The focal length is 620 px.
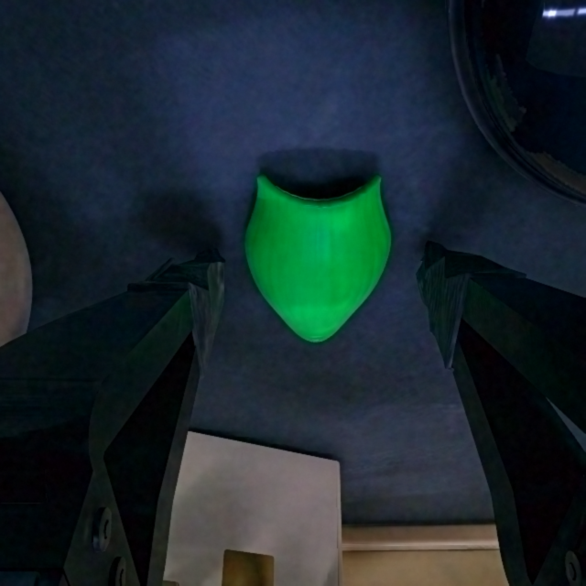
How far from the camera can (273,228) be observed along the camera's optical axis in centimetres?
13.2

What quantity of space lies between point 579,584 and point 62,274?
0.429 ft

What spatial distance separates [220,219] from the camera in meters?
0.142

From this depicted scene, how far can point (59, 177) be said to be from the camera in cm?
13.2

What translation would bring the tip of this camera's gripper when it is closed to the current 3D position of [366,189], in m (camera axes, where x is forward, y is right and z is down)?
(-0.026, 0.008, -0.012)

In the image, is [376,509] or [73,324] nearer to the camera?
[73,324]

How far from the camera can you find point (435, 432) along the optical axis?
22.9 cm

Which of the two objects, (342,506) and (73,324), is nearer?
(73,324)

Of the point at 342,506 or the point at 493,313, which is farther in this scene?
the point at 342,506

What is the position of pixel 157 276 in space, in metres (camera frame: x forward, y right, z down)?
(0.126, -0.028, -0.003)

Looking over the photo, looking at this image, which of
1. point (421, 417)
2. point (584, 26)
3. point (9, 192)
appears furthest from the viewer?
point (421, 417)

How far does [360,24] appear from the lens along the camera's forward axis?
0.104m

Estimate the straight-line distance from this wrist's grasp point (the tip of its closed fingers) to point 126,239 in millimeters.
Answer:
47

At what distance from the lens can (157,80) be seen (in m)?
0.113

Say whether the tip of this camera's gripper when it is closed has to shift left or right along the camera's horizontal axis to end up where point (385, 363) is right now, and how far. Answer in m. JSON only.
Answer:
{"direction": "right", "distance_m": 0.022}

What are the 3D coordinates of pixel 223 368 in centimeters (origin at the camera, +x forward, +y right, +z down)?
(19.4, -2.2, 2.4)

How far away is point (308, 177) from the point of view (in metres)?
0.131

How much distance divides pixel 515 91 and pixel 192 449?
0.165m

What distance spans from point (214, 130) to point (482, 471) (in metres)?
0.197

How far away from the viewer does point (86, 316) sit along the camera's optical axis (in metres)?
0.103

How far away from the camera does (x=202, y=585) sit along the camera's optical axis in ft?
0.640

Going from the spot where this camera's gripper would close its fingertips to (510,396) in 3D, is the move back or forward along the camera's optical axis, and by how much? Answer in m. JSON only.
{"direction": "back", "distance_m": 0.031}

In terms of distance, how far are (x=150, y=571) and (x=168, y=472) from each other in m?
0.017

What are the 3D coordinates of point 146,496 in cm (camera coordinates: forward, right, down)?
(10.7, -2.6, 3.5)

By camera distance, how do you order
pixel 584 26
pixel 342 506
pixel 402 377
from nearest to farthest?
pixel 584 26 < pixel 402 377 < pixel 342 506

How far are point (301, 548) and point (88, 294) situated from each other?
118 millimetres
